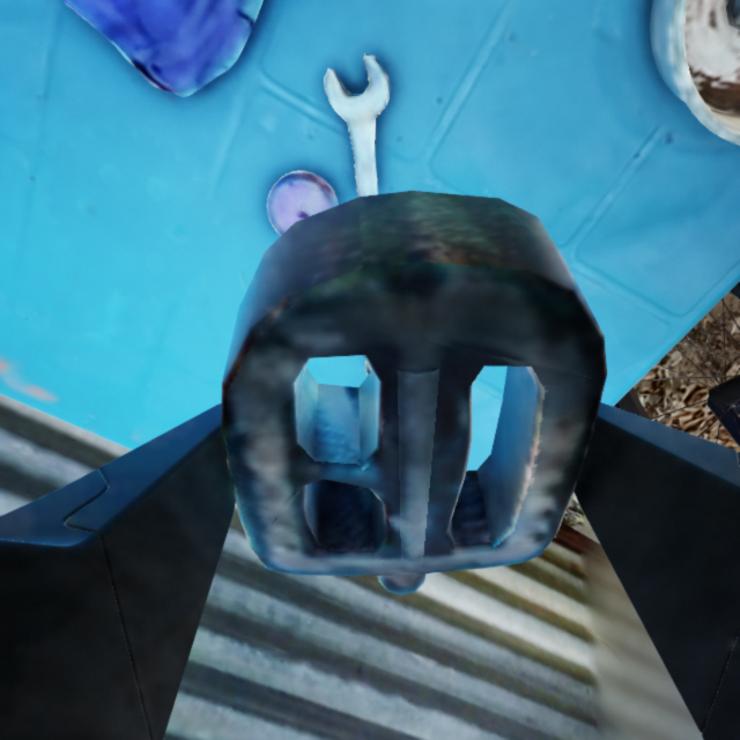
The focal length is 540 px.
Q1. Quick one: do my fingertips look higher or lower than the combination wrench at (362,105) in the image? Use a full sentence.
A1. In the image, the fingertips appear lower than the combination wrench at (362,105).

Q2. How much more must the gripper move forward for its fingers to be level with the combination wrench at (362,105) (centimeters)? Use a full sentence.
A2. Measured along the approach axis, the fingertips are short of the combination wrench at (362,105) by 19.4 centimeters.

